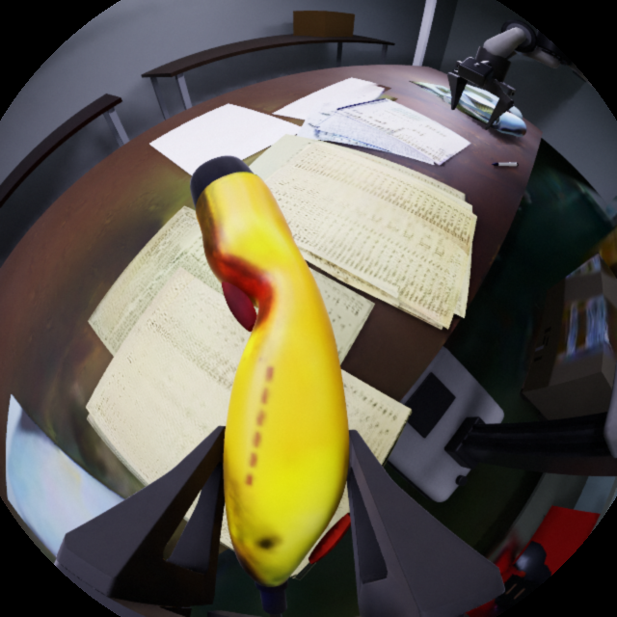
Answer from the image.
Q1. Range to the surface at 462,342?
A1. Around 107.1 cm.

Q2. Range to the white printed sheet at pixel 408,121?
A2. Around 40.0 cm.

Q3. Range to the cream form sheet at pixel 162,255?
A3. Around 25.5 cm.

Q4. Range to the surface at 422,436?
A4. Around 73.1 cm.

Q5. Range to the surface at 166,236?
A5. Around 26.6 cm.

Q6. Range to the surface at 339,347?
A6. Around 21.7 cm.

Q7. Tell me which of the surface at 354,572 and the surface at 293,324 is more distant from the lens.
A7. The surface at 354,572 is further.

Q8. In this picture, how far from the camera is the surface at 521,424?
A8. Maybe 44.4 cm.

